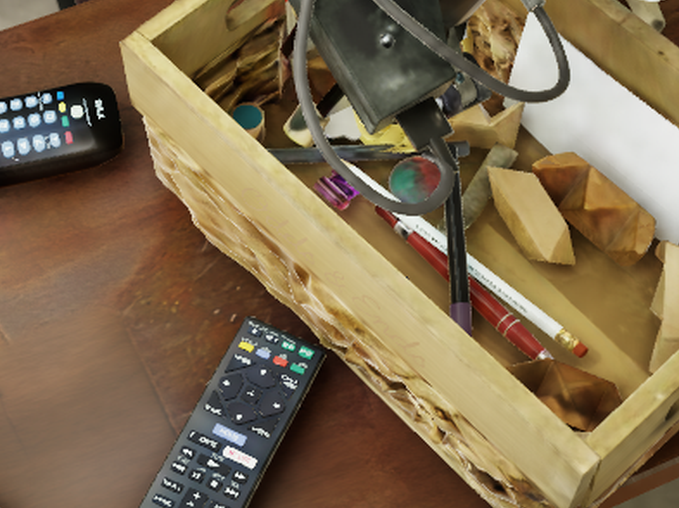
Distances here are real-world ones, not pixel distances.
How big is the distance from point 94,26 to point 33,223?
13.7 centimetres

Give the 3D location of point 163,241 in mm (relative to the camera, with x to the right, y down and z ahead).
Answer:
(-95, -7, 752)

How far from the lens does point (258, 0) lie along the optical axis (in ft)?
2.389

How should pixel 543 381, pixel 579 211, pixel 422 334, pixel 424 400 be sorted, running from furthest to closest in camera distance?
1. pixel 579 211
2. pixel 543 381
3. pixel 424 400
4. pixel 422 334

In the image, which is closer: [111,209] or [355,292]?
[355,292]

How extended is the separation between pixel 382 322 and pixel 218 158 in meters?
0.113

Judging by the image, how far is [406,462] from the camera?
2.269ft

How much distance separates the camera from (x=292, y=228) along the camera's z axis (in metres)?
0.643

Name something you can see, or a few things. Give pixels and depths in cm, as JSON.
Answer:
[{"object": "red pen", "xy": [520, 337], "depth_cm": 70.2}, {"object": "wooden block", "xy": [515, 204], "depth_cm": 73.0}, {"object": "small black remote", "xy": [208, 491], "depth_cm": 66.2}]

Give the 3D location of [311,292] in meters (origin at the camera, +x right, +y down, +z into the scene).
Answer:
(-0.013, 0.019, 0.672)

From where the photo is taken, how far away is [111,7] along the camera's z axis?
0.832 m

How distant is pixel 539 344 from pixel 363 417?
0.095 meters

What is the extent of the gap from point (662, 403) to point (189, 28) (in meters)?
0.290

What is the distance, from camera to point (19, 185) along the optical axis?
768 mm

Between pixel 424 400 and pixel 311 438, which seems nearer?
pixel 424 400

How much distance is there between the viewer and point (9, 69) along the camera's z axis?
0.807m

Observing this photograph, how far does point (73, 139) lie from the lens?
0.752 metres

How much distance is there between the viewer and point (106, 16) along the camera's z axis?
0.829 meters
